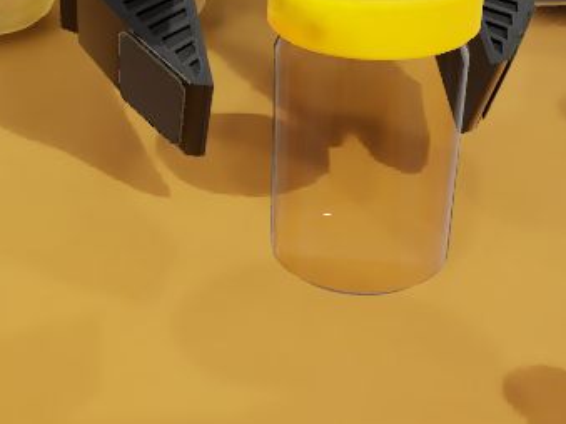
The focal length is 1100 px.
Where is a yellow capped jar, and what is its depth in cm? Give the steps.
Position in the image: (359, 151)
Edges: (272, 163), (457, 171)
Apparent span = √((457 - 272)² + (171 - 163)²) = 185 px
True span ≈ 4.0 cm
Distance = focal length · true span / apparent span = 1100 · 4.0 / 185 = 23.8 cm
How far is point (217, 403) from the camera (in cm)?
20.9
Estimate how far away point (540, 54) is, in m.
0.37
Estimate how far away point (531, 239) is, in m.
0.26
